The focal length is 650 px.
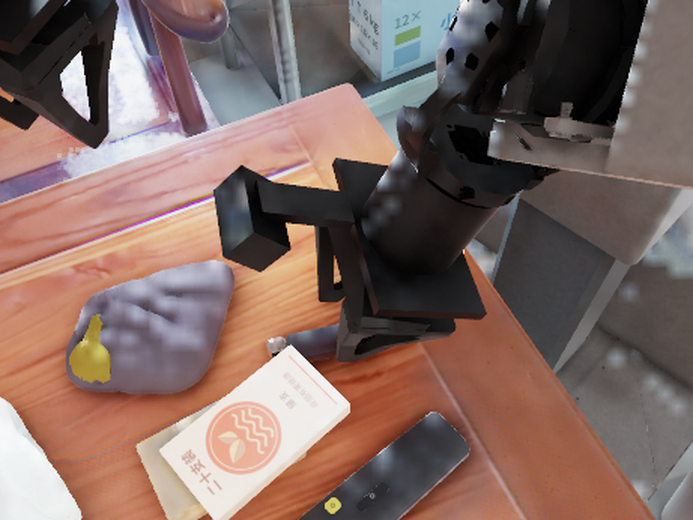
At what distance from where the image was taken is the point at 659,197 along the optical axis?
540 millimetres

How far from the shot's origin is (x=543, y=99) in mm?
259

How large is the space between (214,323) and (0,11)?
8.97 inches

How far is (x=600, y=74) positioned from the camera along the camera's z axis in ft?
0.841

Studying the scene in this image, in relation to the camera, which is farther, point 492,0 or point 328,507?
point 328,507

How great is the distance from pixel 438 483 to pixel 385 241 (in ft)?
0.505

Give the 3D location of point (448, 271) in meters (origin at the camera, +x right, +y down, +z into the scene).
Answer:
(0.055, 0.007, 0.352)

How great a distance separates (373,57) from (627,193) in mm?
951

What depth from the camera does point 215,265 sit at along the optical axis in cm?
46.2

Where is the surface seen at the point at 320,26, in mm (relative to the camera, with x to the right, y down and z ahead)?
(-60, -537, 1558)

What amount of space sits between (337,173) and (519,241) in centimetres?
41.5

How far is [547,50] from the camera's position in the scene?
241 mm

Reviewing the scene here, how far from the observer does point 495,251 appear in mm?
1044

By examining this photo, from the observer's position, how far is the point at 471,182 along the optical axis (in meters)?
0.294

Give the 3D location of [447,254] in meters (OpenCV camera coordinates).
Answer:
(0.051, -0.002, 0.332)

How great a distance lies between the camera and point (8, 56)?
277mm

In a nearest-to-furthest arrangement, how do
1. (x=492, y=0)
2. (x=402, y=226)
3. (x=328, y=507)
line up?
(x=492, y=0) < (x=402, y=226) < (x=328, y=507)

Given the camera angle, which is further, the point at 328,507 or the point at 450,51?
the point at 328,507

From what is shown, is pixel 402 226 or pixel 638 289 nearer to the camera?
pixel 402 226

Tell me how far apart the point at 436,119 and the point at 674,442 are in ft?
2.545

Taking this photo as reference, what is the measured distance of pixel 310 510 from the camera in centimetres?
36.6

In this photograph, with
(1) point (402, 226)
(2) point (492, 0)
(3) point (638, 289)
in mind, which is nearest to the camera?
(2) point (492, 0)

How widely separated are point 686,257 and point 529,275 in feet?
0.710
